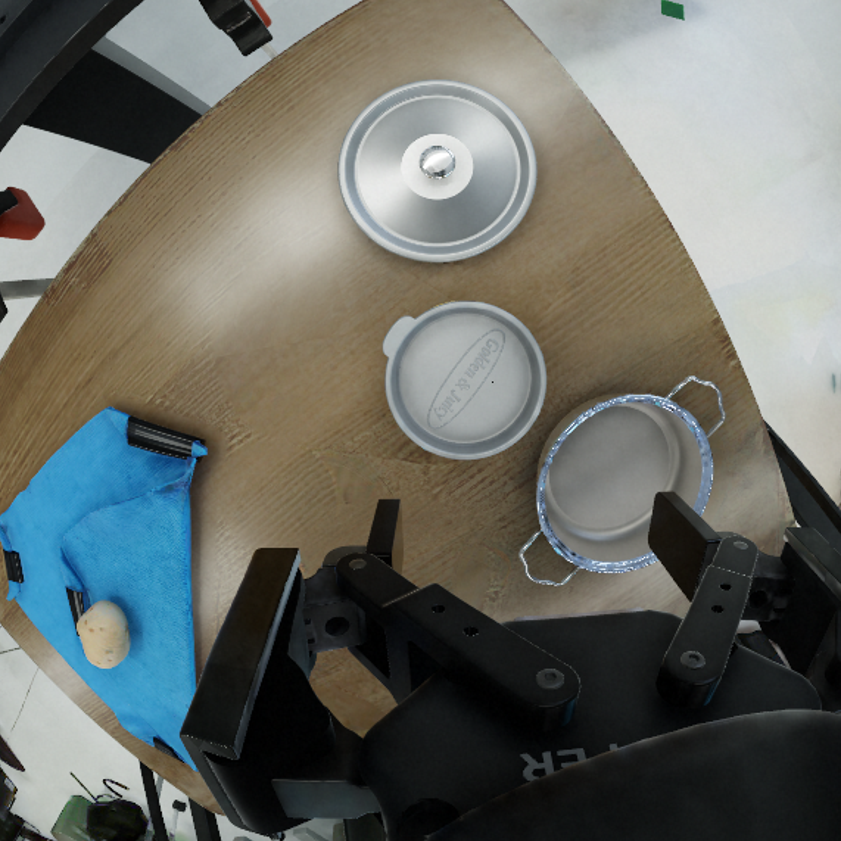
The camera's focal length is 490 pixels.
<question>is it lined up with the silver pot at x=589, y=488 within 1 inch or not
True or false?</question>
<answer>False.</answer>
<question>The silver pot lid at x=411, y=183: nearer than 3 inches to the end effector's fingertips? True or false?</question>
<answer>False.</answer>
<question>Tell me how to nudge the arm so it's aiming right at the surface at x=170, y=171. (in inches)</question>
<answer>Left 7.0 inches, then up 5.8 inches.</answer>
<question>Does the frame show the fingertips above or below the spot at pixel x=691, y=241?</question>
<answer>Below.</answer>
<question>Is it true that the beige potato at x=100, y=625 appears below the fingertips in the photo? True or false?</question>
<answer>True.</answer>
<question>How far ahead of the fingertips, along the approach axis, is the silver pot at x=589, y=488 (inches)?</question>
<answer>3.5 inches.</answer>
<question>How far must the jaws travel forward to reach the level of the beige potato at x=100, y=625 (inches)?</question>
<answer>2.0 inches.</answer>
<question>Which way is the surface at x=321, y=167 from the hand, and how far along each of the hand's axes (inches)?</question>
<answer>Left 3.6 inches, then up 5.4 inches, then forward 3.7 inches.</answer>
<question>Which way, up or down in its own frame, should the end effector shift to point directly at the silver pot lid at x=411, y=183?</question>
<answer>Up.</answer>
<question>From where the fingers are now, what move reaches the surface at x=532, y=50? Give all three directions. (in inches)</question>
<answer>Right 0.7 inches, then up 8.1 inches, then forward 3.7 inches.</answer>
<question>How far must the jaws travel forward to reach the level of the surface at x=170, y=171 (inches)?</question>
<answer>3.6 inches.</answer>
